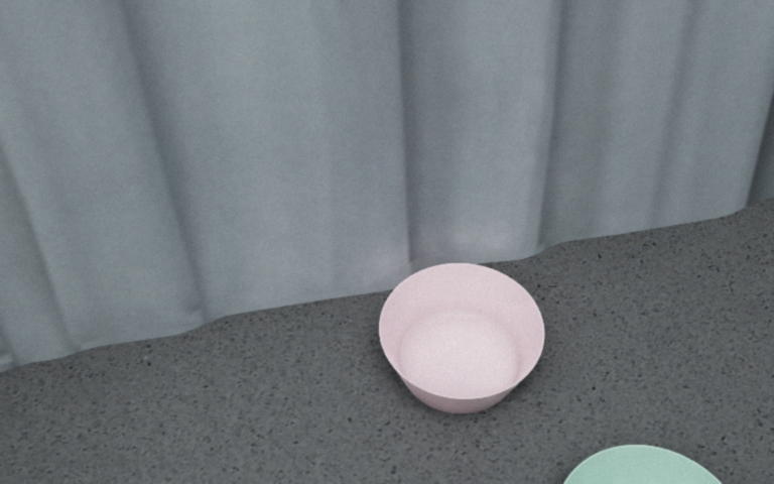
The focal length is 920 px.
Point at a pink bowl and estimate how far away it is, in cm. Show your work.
Location: (459, 354)
Edges: (406, 278), (514, 387)
Size in pixels = √((514 - 406)² + (387 - 278)²) = 153 px
Physical size ≈ 11.0 cm
Distance = focal length · physical size / size in pixels = 920 · 11.0 / 153 = 66.1 cm
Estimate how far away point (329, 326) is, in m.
0.700
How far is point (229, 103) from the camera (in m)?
0.594
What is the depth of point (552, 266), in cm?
73.5
